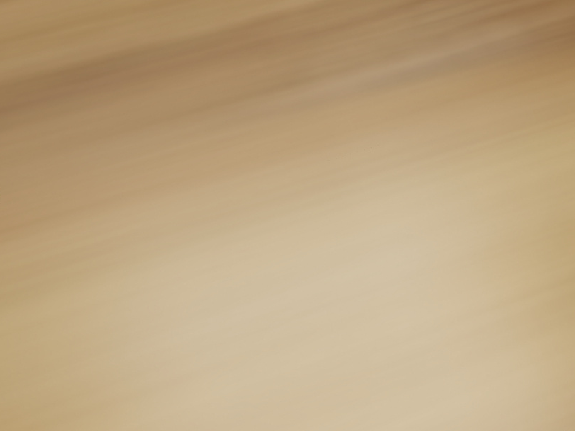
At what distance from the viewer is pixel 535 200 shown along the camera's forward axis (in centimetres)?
26.4

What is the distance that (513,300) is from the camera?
245 mm

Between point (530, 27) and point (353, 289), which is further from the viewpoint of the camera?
point (530, 27)

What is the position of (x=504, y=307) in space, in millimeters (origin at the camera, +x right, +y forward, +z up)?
(71, 244, -30)

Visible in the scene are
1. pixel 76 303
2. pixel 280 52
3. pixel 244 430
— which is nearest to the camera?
pixel 244 430

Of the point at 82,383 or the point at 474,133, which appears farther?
the point at 474,133

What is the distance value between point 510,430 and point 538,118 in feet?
0.395

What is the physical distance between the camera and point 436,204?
26.4cm

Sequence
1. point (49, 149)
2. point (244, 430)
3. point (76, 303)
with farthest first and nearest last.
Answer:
point (49, 149)
point (76, 303)
point (244, 430)

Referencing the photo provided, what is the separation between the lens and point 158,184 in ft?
0.886

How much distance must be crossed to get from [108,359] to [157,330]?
1.7cm

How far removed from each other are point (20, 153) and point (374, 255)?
13.2cm

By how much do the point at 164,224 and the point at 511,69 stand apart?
149mm

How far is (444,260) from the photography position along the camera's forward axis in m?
0.253

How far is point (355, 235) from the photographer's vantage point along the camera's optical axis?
0.258 metres

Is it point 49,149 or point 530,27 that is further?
point 530,27

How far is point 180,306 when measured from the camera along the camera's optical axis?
247 mm

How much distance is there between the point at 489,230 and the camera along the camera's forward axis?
0.258m

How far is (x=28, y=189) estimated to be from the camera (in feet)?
0.885

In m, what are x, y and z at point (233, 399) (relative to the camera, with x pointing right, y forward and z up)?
(-0.016, 0.232, -0.055)

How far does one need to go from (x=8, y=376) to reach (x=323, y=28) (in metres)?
0.174

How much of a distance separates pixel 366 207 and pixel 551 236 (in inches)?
2.57

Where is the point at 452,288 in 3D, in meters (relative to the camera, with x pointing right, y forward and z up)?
(0.055, 0.248, -0.024)
